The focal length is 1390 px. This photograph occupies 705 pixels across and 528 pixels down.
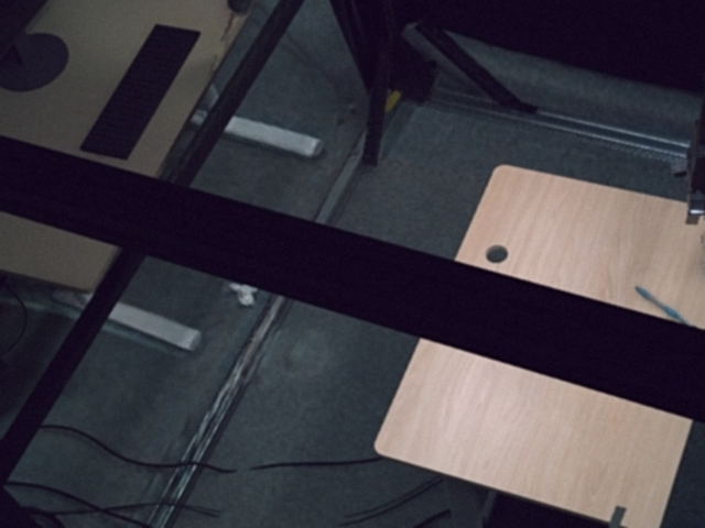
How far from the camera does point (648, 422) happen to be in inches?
110.66

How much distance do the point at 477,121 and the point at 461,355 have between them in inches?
54.73

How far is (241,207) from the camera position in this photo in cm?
111.4

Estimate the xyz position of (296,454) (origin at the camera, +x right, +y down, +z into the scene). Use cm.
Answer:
(-14.5, 49.7, 362.7)

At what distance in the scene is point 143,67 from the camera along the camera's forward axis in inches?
136.38

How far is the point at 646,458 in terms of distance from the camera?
9.077 feet

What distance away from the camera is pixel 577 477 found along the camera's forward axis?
2.766 meters

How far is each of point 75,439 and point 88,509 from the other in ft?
0.731

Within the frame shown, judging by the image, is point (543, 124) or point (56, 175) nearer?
point (56, 175)

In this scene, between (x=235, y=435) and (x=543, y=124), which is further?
(x=543, y=124)

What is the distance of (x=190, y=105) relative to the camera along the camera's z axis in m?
3.388

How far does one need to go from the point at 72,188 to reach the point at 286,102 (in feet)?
10.675

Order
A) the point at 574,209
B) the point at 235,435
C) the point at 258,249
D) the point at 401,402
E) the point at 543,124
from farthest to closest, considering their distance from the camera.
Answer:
the point at 543,124 → the point at 235,435 → the point at 574,209 → the point at 401,402 → the point at 258,249

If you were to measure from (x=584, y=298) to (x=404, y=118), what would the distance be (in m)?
3.284

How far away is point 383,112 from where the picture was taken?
13.492 ft

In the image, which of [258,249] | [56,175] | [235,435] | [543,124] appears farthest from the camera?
[543,124]

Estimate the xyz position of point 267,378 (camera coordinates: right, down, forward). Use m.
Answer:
(-0.231, 0.312, 3.780)

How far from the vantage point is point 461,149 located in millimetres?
4153

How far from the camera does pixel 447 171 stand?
4.111 m

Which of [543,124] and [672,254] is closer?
[672,254]

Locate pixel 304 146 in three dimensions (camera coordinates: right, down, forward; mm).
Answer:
(-145, -354, 4210)

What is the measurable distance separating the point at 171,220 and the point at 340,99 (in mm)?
3269

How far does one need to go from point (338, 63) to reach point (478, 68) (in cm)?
55.1
